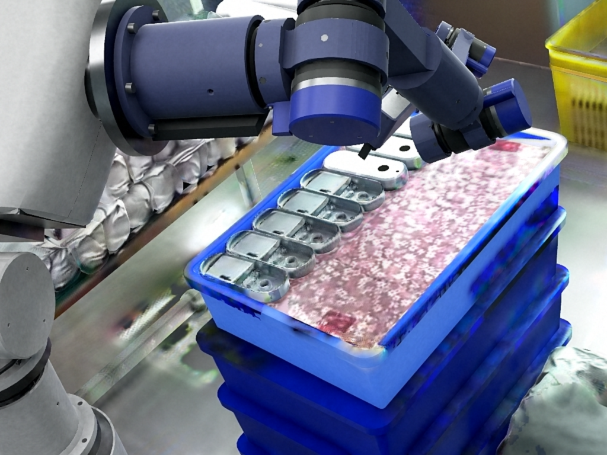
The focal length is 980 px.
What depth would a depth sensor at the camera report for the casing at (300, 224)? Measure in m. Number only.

1.77

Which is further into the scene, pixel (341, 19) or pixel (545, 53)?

pixel (545, 53)

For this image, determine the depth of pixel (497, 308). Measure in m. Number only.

1.77

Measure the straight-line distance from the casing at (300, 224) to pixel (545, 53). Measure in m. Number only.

1.63

